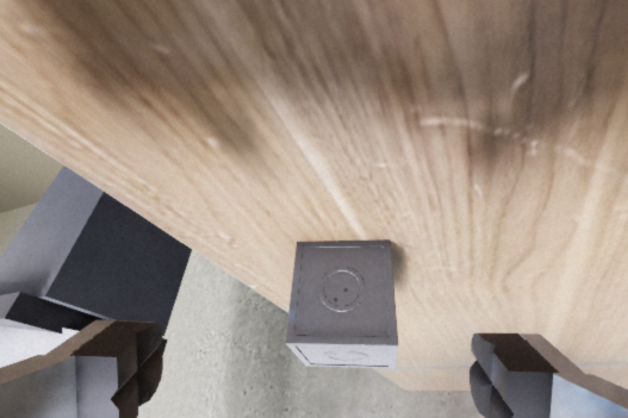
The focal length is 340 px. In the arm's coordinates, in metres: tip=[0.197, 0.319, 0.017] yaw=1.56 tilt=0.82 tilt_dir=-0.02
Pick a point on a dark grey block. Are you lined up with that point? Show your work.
Dark grey block: at (323, 293)
Where the gripper would land if lowered vertically: (328, 143)
Gap right in the image ≈ -0.001 m
Gap up in the image ≈ -0.078 m
Image right, in the arm's axes = (cos(yaw), sin(yaw)) = (cos(1.56), sin(1.56)) = (0.011, 1.000)
Image up, in the arm's axes = (-sin(yaw), cos(yaw)) = (-1.000, 0.011)
Move = gap right * image right + gap up * image up = -0.001 * (0.011, 1.000) + (-0.078) * (-1.000, 0.011) = (0.078, -0.002) m
Goal = tip + move = (0.197, 0.319) + (0.078, -0.002) = (0.275, 0.317) m
Length of the move = sqrt(0.078^2 + (-0.002)^2) = 0.078 m
Lined up (within 0.02 m)? 0.078 >= 0.02, so no
